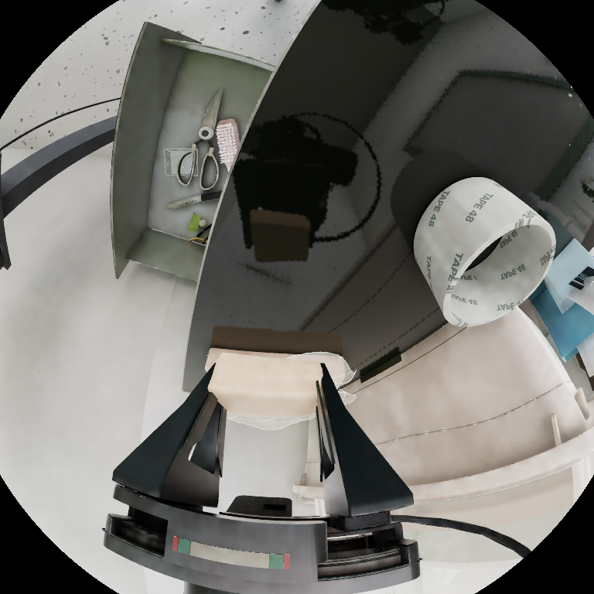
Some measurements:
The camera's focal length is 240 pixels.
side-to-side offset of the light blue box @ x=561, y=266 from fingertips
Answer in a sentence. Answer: With respect to the gripper tips, the lateral displacement of the light blue box @ x=561, y=266 is 253 millimetres right.
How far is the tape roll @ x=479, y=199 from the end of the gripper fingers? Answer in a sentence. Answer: From the end effector fingertips to the tape roll it is 137 millimetres.
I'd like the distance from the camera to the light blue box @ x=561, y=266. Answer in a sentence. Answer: The image puts the light blue box @ x=561, y=266 at a depth of 117 millimetres.
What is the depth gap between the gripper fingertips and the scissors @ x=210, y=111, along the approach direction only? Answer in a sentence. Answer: Counting only the direction the gripper points, the scissors @ x=210, y=111 are ahead of the jaw tips by 320 millimetres.
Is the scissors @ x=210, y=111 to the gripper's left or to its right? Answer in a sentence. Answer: Compared with the jaws, the scissors @ x=210, y=111 are off to the left.
